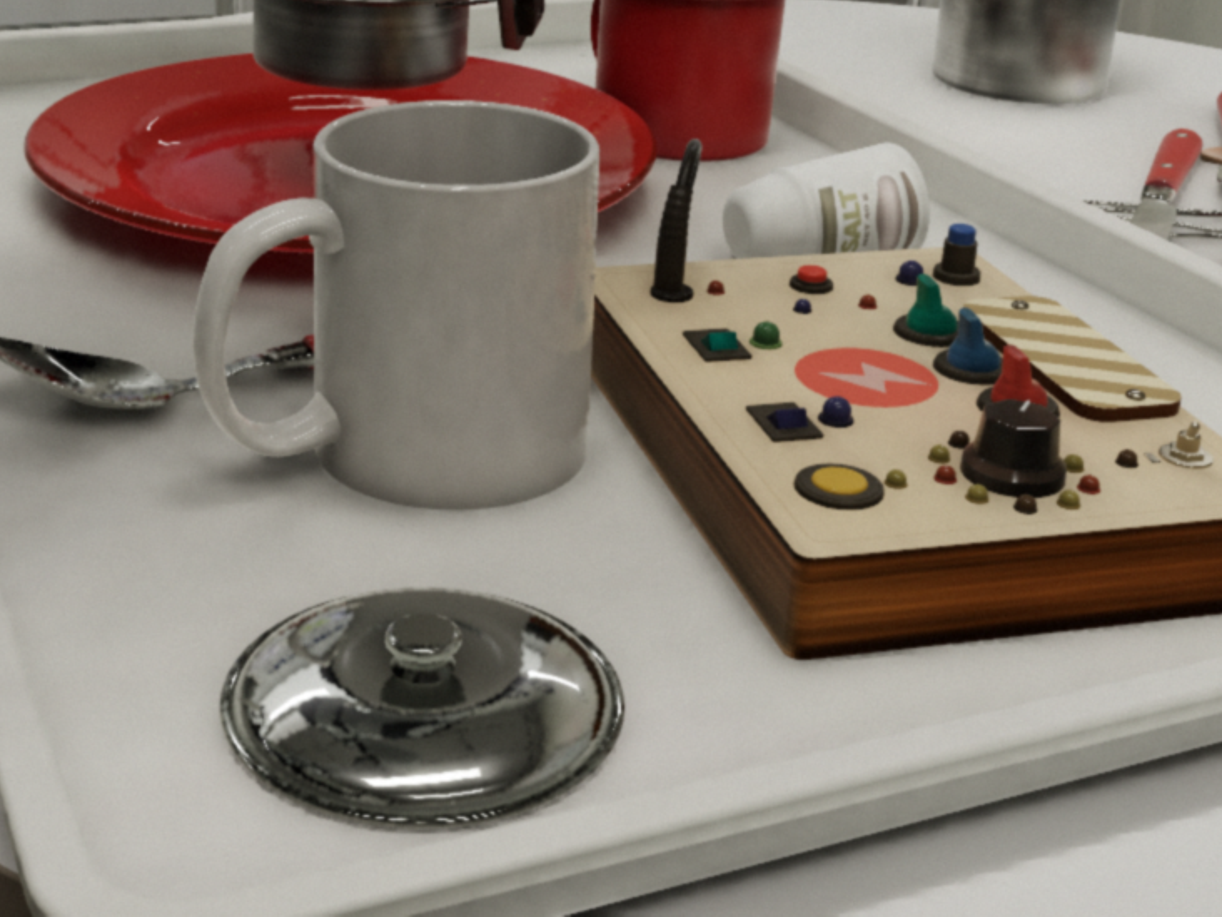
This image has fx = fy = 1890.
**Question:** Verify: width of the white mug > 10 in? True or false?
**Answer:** false

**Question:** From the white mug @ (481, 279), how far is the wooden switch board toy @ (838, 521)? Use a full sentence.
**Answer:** A straight line from the white mug @ (481, 279) to the wooden switch board toy @ (838, 521) would be 4.5 in long.

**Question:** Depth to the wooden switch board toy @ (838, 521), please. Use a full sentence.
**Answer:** The wooden switch board toy @ (838, 521) appears at a camera distance of 18.6 in.

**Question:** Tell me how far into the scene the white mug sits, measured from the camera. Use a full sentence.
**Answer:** Seen from the camera, the white mug lies at a depth of 20.0 in.

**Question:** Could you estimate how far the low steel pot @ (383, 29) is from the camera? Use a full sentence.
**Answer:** The picture puts the low steel pot @ (383, 29) at a depth of 28.7 in.

